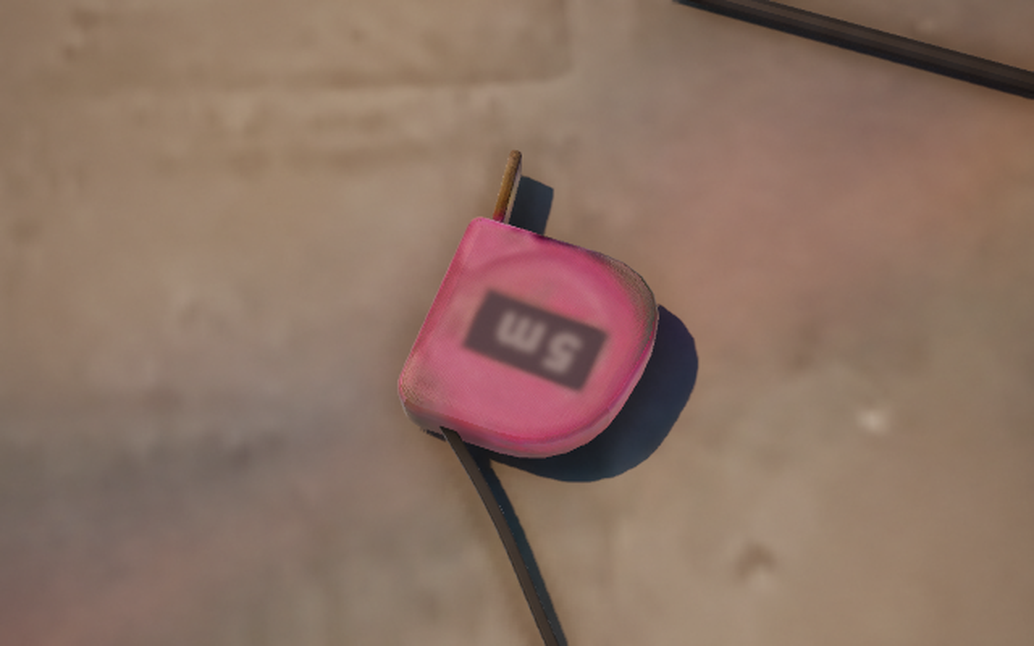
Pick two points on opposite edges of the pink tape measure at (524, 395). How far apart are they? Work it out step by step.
True size ≈ 6.4 cm
Endpoints: (407, 358), (609, 423)
Size in pixels = √((609 - 407)² + (423 - 358)²) = 212 px
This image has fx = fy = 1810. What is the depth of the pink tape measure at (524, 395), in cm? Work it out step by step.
Distance = focal length · true size / size in pixels = 1810 · 6.4 / 212 = 54.6 cm
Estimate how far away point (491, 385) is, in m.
0.542
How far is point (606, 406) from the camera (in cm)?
54.1
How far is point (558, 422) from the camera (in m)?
0.538
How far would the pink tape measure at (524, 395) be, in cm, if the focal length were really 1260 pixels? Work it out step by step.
Distance = focal length · true size / size in pixels = 1260 · 6.4 / 212 = 38.0 cm
